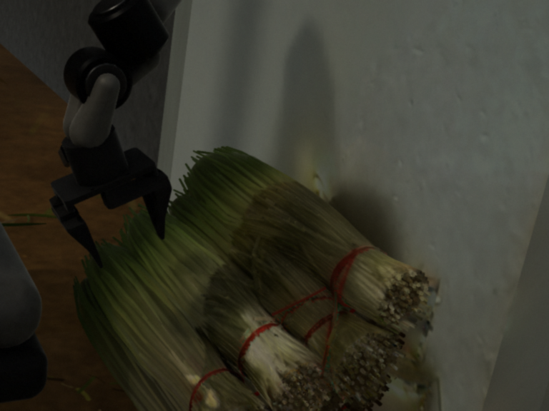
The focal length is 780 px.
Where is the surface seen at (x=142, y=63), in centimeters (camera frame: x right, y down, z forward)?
(-13.4, -14.4, 79.2)

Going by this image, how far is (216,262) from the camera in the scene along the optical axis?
3.385 ft

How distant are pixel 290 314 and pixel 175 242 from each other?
244mm

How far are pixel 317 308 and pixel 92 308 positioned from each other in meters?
0.42

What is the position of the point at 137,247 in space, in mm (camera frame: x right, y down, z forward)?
(-199, 62, 1131)

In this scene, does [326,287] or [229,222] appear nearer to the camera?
[326,287]

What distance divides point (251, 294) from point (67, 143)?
308mm

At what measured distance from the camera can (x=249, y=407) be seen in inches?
32.26

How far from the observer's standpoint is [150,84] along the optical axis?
6.627ft

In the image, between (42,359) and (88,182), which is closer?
(88,182)

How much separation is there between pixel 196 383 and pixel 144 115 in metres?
1.30

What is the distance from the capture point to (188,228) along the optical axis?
1.12 meters

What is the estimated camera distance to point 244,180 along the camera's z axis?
111.8 centimetres

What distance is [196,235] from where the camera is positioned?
1.10 metres

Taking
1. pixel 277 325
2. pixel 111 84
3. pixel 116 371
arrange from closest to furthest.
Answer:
1. pixel 111 84
2. pixel 277 325
3. pixel 116 371

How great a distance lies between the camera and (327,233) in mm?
965

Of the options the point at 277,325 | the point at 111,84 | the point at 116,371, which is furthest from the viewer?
the point at 116,371

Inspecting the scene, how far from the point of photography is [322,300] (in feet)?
3.03

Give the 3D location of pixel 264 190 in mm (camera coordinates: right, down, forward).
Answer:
(-14, -21, 1074)

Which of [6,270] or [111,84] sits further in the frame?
[6,270]

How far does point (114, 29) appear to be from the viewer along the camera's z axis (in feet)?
2.47

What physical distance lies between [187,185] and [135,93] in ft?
2.97

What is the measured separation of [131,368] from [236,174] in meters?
0.31
